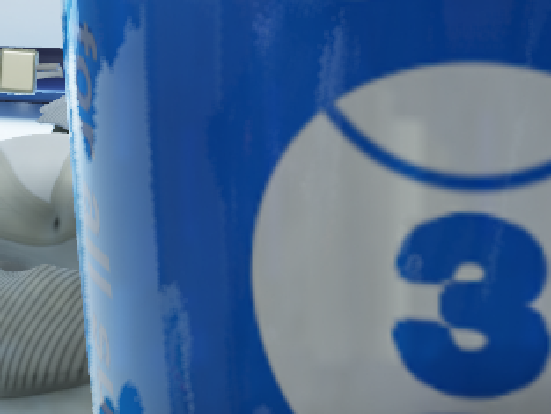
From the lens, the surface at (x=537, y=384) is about 9.9 centimetres away.
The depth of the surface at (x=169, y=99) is 10.6 centimetres.
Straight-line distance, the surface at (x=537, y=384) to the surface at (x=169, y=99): 3.0 centimetres.
